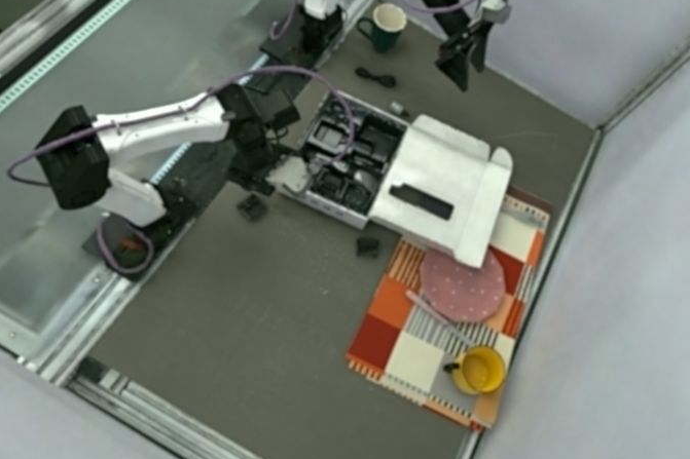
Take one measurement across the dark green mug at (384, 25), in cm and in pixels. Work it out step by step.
Actual size ~ 11.0 cm
Edge pixels: (369, 38), (402, 12)
Apparent size = sqrt((402 - 369)**2 + (38 - 12)**2) = 42 px
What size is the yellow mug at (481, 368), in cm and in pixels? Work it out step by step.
Actual size ~ 11.1 cm
Edge pixels: (456, 385), (501, 357)
Apparent size = sqrt((501 - 456)**2 + (385 - 357)**2) = 53 px
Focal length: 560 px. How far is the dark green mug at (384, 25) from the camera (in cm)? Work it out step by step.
Distance = focal length * actual size / apparent size = 560 * 11.0 / 42 = 146.7 cm
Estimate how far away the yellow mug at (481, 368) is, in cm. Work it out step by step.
Distance = focal length * actual size / apparent size = 560 * 11.1 / 53 = 117.3 cm
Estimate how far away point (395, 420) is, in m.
1.123
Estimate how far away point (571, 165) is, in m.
1.494
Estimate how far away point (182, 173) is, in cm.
122.3
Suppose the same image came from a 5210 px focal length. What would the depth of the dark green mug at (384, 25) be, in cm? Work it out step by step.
Distance = focal length * actual size / apparent size = 5210 * 11.0 / 42 = 1364.5 cm
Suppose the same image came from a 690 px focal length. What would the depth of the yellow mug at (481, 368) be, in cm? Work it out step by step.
Distance = focal length * actual size / apparent size = 690 * 11.1 / 53 = 144.5 cm
